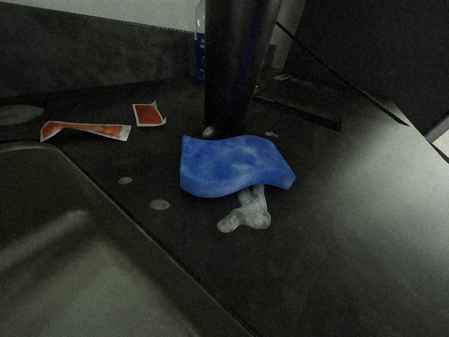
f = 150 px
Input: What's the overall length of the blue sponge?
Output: I make the blue sponge about 10.9cm.
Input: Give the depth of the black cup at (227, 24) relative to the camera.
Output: Around 15.5cm.
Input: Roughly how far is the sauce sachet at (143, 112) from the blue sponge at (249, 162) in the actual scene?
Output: I'd say 18.4cm.
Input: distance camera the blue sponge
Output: It's about 15.4cm away.
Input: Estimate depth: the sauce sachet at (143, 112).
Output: It's about 23.0cm away.
